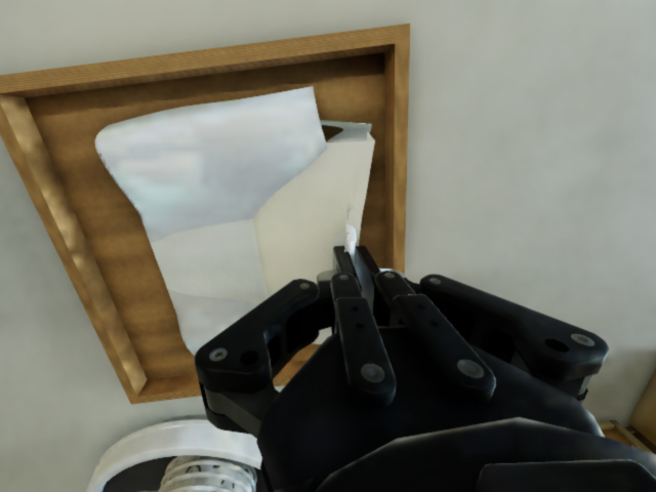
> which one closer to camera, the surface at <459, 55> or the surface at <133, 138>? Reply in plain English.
Between the surface at <459, 55> and the surface at <133, 138>, the lens is nearest to the surface at <133, 138>.
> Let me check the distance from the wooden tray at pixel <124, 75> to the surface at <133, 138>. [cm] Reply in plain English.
distance from the wooden tray at pixel <124, 75> to the surface at <133, 138> is roughly 3.2 centimeters
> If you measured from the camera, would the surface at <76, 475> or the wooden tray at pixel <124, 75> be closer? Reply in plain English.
Comparing the surface at <76, 475> with the wooden tray at pixel <124, 75>, the nearer to the camera is the wooden tray at pixel <124, 75>.
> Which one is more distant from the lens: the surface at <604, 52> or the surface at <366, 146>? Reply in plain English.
Of the two, the surface at <604, 52> and the surface at <366, 146>, the farther is the surface at <604, 52>.
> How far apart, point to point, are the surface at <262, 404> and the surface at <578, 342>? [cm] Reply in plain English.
The surface at <578, 342> lies at a distance from the surface at <262, 404> of about 9.7 centimeters.
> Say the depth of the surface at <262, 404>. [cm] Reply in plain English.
From the viewpoint of this photo, the surface at <262, 404> is 7.7 centimeters away.
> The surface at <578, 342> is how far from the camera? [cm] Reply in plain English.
The surface at <578, 342> sits 9.3 centimeters from the camera.
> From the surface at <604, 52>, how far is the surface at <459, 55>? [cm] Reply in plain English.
The real-world distance between the surface at <604, 52> and the surface at <459, 55> is approximately 9.3 centimeters.
